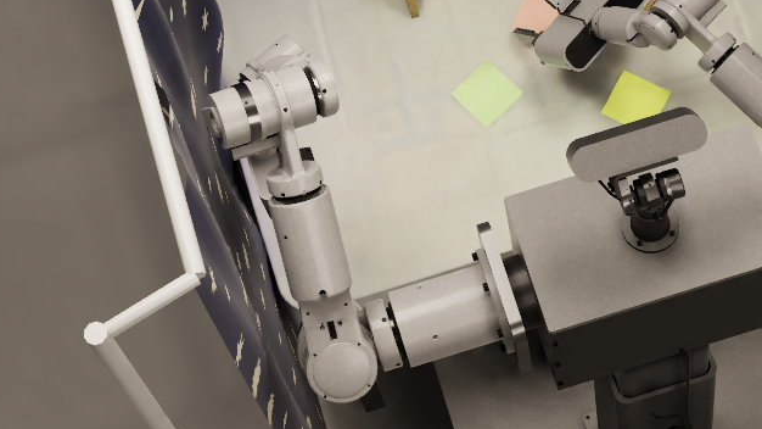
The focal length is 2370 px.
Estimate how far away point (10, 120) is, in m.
4.39
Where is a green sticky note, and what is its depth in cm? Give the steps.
Pixel: (476, 96)
Edge pixels: (468, 111), (504, 75)
Size in pixels = sqrt((504 - 468)^2 + (111 - 75)^2) = 51 px
Real size: about 7.6 cm
Depth = focal length * real size / size in pixels = 2370 * 7.6 / 51 = 353.2 cm
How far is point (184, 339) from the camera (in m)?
4.16
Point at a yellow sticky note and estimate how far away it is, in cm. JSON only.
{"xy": [649, 100], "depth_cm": 344.2}
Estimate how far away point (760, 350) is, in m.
3.73
